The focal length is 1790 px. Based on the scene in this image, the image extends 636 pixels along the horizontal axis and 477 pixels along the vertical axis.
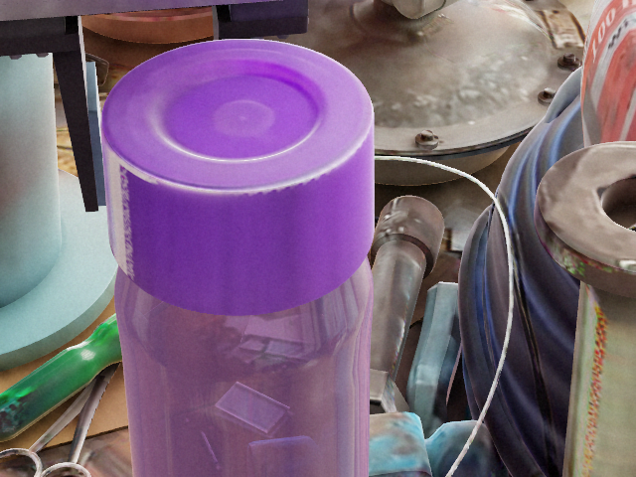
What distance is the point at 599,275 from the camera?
1.518ft

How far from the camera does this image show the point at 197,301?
468mm

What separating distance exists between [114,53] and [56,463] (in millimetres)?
305

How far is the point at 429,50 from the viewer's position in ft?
2.79

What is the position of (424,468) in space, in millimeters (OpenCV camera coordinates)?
(40, 86, 671)

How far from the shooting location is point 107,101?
18.76 inches

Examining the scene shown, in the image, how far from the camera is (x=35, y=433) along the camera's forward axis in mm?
736

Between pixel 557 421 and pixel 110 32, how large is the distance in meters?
0.41

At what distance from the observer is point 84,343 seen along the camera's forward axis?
0.75 m

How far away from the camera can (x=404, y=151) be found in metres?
0.81

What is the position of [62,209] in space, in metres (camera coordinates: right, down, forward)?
(-0.119, -0.014, 0.831)

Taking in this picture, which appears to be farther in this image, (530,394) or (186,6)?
(530,394)

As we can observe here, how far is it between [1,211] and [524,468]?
0.24 m

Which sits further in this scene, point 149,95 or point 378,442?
point 378,442

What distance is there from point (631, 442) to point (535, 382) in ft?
0.52

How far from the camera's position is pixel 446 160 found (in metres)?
0.85

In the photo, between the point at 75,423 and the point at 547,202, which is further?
the point at 75,423
